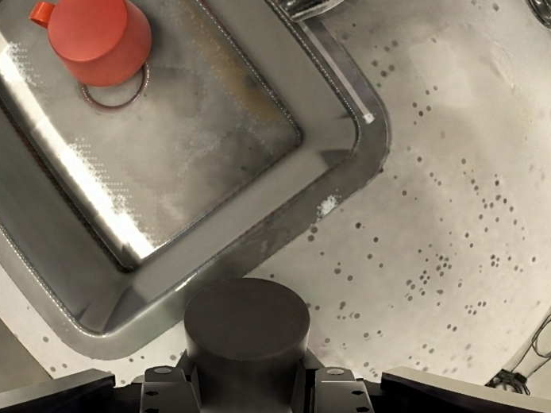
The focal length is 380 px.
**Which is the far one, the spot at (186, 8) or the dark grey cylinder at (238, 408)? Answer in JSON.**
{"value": "spot at (186, 8)"}

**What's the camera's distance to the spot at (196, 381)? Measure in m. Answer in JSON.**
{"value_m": 0.113}

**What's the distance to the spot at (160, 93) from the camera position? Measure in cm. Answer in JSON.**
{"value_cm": 21.3}

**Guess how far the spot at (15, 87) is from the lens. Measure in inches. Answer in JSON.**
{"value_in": 7.6}

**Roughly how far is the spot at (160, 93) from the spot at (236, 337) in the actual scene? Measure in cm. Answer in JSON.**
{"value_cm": 15.8}

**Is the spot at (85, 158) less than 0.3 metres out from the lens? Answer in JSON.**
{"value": true}

